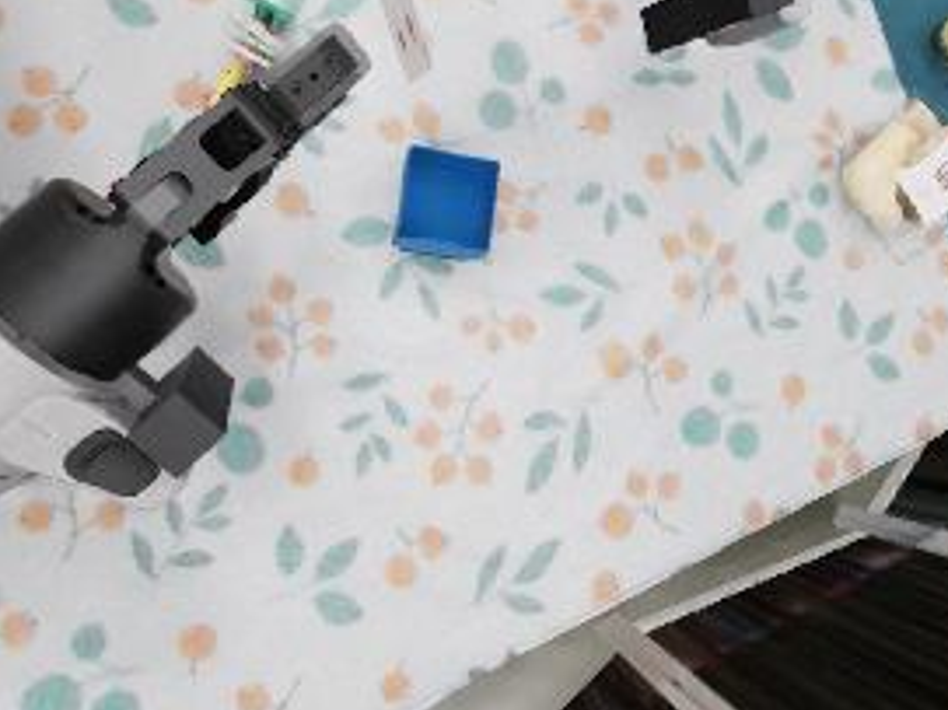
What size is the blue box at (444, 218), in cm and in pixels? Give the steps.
Physical size ≈ 7.1 cm
Endpoints: (439, 258), (454, 154)
Size in the image = √((454 - 439)² + (258 - 154)²) = 105 px
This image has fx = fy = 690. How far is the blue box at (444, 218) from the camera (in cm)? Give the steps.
Depth = focal length × physical size / size in the image = 690 × 7.1 / 105 = 46.7 cm
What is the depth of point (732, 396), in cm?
54.4
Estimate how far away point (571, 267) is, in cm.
52.3
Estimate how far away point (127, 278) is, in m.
0.261
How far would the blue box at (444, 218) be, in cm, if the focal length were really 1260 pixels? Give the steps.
Depth = focal length × physical size / size in the image = 1260 × 7.1 / 105 = 85.2 cm
